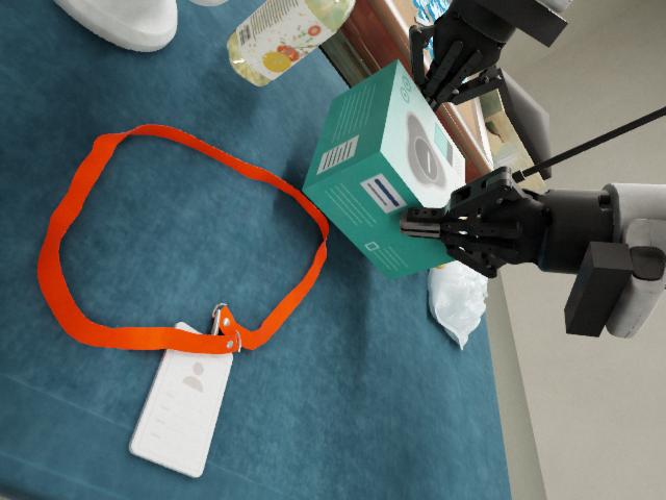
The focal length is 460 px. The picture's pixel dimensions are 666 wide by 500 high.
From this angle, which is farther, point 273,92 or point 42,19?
point 273,92

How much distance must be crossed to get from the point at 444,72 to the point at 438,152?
0.296 ft

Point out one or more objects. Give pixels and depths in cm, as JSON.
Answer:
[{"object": "orange lanyard", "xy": [48, 276], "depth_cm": 27.5}, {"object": "teal box", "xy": [364, 168], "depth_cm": 42.1}, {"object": "drink bottle", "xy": [273, 30], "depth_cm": 49.1}, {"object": "id card", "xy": [193, 405], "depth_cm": 32.1}]

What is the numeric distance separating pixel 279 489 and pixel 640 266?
32.0 cm

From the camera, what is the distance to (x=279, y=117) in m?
0.58

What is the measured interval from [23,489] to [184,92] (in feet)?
1.14

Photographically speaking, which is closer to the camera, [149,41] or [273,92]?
[149,41]

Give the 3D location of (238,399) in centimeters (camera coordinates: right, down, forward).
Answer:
(-7.4, 11.7, 36.1)

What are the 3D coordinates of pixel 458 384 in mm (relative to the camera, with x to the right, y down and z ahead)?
(194, 208, 711)

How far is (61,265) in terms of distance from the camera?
289 mm

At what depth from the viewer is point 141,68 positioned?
411 millimetres

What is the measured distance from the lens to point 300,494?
0.38 metres

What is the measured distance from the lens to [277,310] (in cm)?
43.2

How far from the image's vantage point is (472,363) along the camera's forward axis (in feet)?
2.61

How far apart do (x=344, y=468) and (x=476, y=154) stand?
1.11 meters

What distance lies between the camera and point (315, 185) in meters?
0.45

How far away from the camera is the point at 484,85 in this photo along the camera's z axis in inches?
21.06

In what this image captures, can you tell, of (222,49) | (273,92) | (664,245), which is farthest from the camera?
(273,92)
